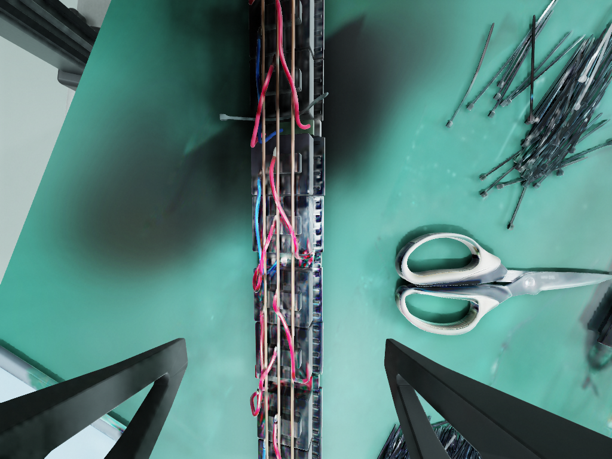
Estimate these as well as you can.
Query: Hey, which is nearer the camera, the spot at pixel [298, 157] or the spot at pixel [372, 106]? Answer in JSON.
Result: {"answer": "spot at pixel [298, 157]"}
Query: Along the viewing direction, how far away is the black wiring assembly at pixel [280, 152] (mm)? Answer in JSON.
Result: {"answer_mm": 182}
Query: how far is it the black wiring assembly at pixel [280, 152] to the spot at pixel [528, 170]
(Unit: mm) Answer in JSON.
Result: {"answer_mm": 205}
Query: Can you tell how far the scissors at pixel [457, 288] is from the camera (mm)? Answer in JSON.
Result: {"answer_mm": 206}
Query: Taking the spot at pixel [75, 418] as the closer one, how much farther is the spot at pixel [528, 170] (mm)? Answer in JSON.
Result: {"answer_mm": 148}
